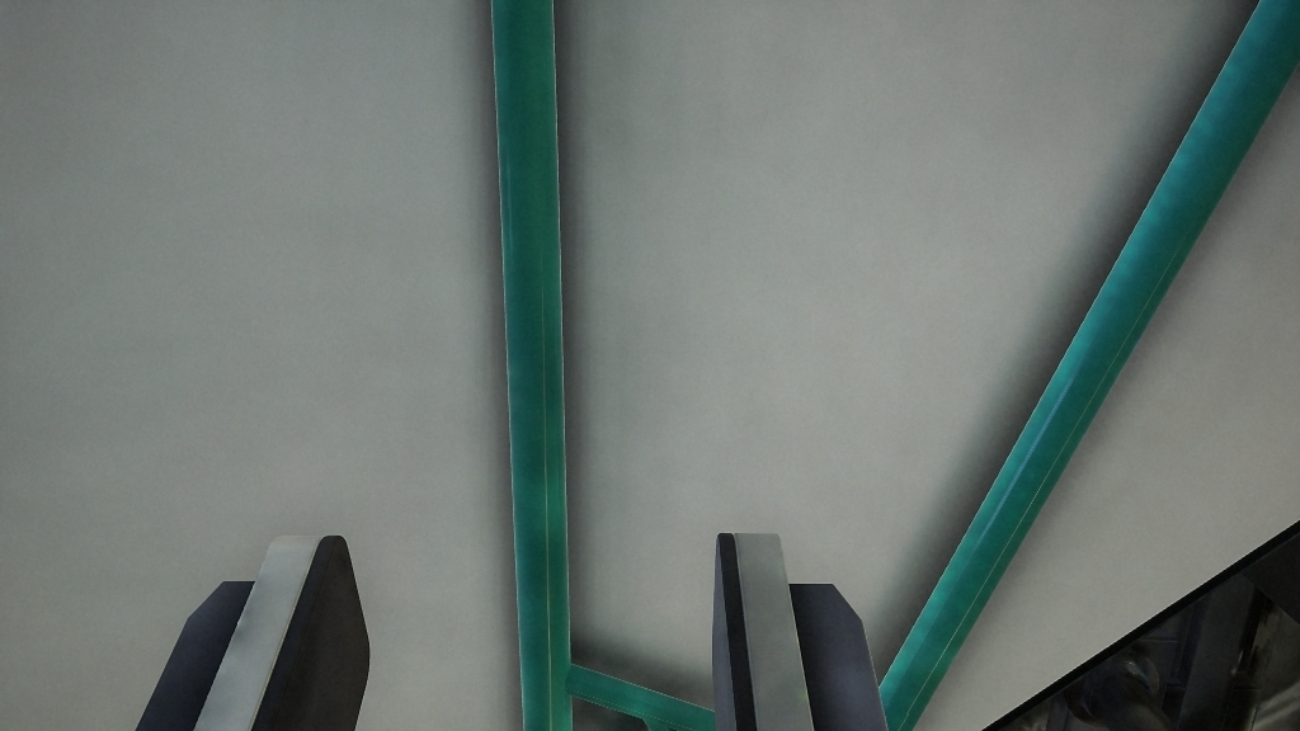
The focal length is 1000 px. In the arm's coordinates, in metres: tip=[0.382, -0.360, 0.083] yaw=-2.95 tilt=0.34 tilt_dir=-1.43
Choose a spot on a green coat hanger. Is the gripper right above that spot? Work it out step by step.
Green coat hanger: pixel (1254, 51)
Spot straight below the gripper: (568, 418)
Gap right in the image ≈ 0.093 m
Gap up in the image ≈ 0.055 m
Image right, in the arm's axes = (cos(yaw), sin(yaw)) = (cos(-2.95), sin(-2.95)) = (-0.982, -0.190)
Image up, in the arm's axes = (-sin(yaw), cos(yaw)) = (0.190, -0.982)
Move = gap right * image right + gap up * image up = 0.093 * (-0.982, -0.190) + 0.055 * (0.190, -0.982) = (-0.081, -0.072) m
New position = tip + move = (0.382, -0.360) + (-0.081, -0.072) = (0.301, -0.432) m
Length of the move = sqrt((-0.081)^2 + (-0.072)^2) = 0.108 m
Lined up (within 0.02 m)? 0.108 >= 0.02, so no
